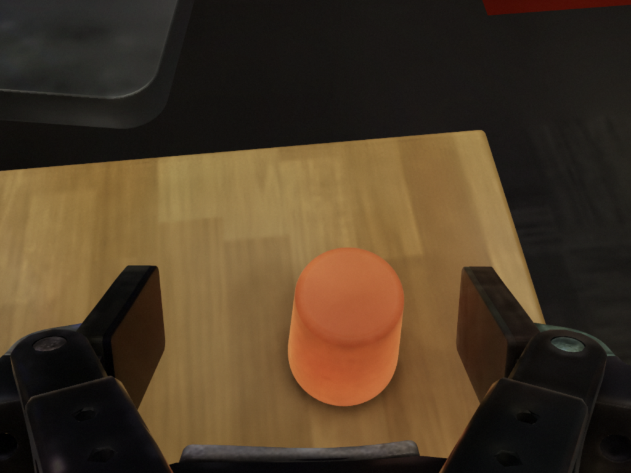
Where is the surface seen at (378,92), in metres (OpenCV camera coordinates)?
(0.129, -0.295, 1.286)

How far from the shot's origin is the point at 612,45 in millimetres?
1356

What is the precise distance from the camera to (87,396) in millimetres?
79

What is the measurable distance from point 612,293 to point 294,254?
95.6 centimetres

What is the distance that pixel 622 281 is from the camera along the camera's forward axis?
107.1 cm

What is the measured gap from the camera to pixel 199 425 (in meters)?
0.22

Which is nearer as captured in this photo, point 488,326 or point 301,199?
point 488,326

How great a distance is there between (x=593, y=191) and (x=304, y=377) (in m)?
1.09

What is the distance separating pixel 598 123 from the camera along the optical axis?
4.091ft

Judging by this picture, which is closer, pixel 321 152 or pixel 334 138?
pixel 321 152

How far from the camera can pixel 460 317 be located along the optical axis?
0.14 m

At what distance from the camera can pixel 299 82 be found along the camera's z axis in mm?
1300

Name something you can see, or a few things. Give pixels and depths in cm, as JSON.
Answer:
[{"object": "orange plastic cup", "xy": [346, 326], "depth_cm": 18.3}]

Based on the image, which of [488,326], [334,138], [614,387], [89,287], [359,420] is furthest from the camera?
[334,138]

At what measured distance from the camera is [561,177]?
46.46 inches

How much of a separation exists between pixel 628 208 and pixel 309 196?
1048 mm

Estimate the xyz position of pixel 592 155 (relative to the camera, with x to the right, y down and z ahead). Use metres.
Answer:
(0.533, -0.156, 1.207)

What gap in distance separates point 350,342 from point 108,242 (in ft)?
0.41
